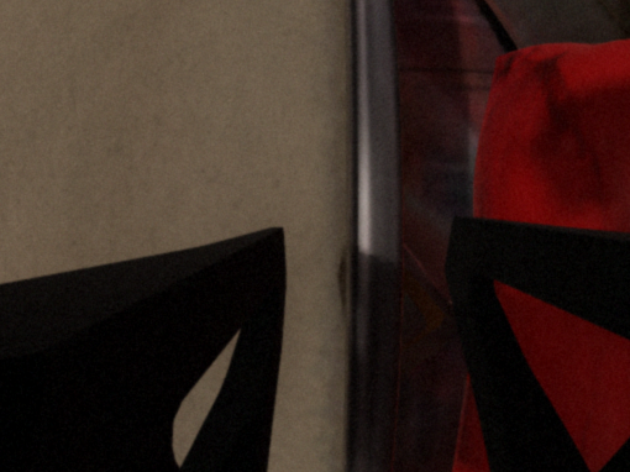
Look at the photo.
Comparing the spot at column 493, row 210 and the spot at column 562, row 158, the more distant object is the spot at column 493, row 210.
Relative to the camera, the spot at column 32, row 351 sits at a depth of 12 mm.
The actual distance between the spot at column 173, row 27 and the spot at column 542, row 229 is close to 150 mm.
Of the two, the spot at column 62, row 232 and the spot at column 599, row 189, the one nearest the camera is the spot at column 599, row 189.
